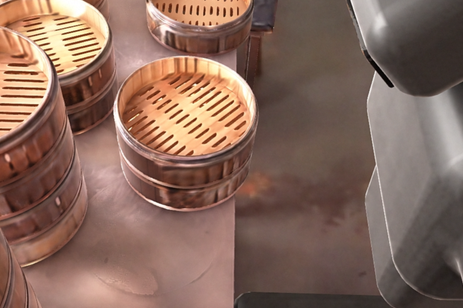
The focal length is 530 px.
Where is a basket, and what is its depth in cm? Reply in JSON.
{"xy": [171, 76], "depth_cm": 85.5}
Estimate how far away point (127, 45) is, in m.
1.025
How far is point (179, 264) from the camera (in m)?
0.767
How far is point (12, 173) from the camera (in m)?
0.589
